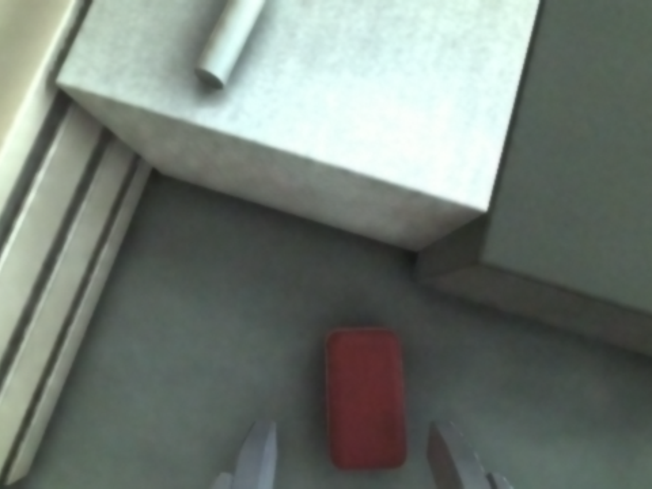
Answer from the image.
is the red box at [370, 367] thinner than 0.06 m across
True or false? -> True.
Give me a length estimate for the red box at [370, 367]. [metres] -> Roughly 0.045 m.
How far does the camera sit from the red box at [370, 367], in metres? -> Roughly 0.127 m.
